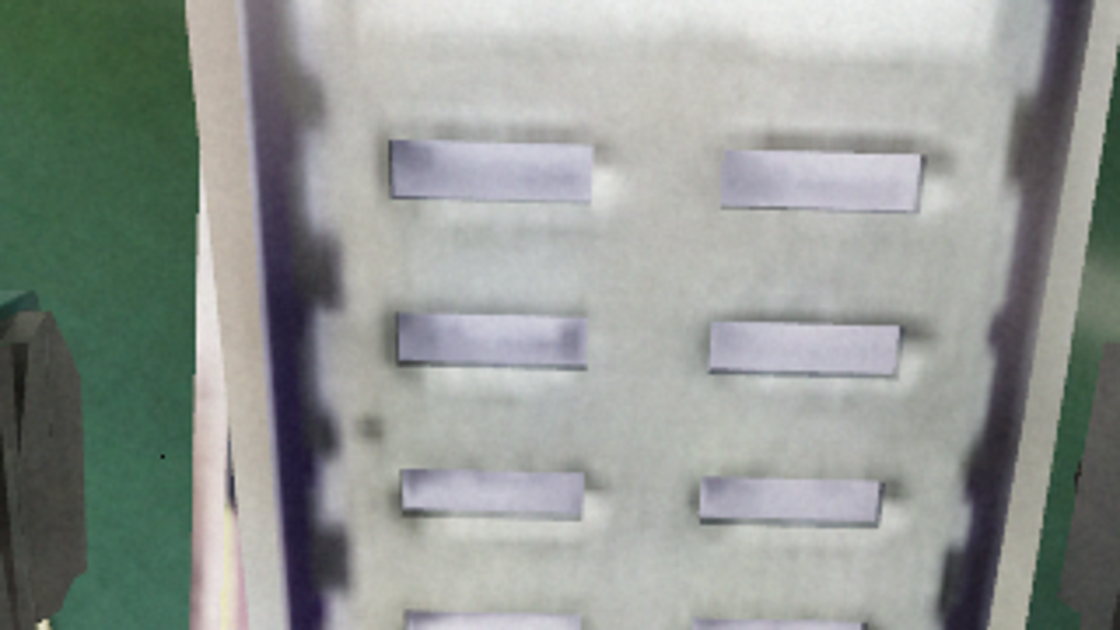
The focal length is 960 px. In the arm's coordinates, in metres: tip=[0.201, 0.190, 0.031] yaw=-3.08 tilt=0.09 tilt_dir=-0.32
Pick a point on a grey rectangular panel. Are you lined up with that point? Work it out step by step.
Grey rectangular panel: at (638, 232)
Spot straight below the gripper: (602, 379)
Gap right in the image ≈ 0.003 m
Gap up in the image ≈ 0.015 m
Image right, in the arm's axes = (cos(yaw), sin(yaw)) = (cos(-3.08), sin(-3.08)) = (-0.998, -0.062)
Image up, in the arm's axes = (-sin(yaw), cos(yaw)) = (0.062, -0.998)
Move = gap right × image right + gap up × image up = 0.003 × (-0.998, -0.062) + 0.015 × (0.062, -0.998) = (-0.002, -0.015) m
New position = tip + move = (0.201, 0.190) + (-0.002, -0.015) = (0.199, 0.175) m
Length of the move = √((-0.002)² + (-0.015)²) = 0.015 m
Lined up (within 0.02 m)? 0.015 < 0.02, so yes
